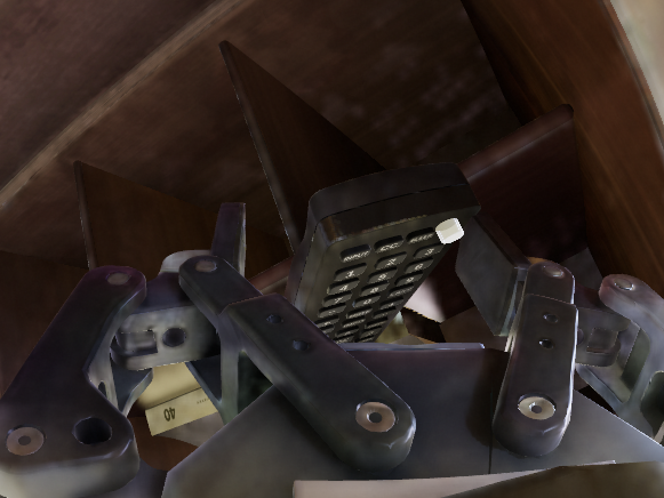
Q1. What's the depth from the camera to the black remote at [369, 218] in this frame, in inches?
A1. Depth: 5.8 in.

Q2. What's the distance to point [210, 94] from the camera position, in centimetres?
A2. It's 30.5 cm away.

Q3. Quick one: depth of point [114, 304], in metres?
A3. Point [114, 304] sits about 0.101 m away.

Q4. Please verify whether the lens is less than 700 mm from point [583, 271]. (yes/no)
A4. yes

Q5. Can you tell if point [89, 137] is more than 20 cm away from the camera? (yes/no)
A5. yes

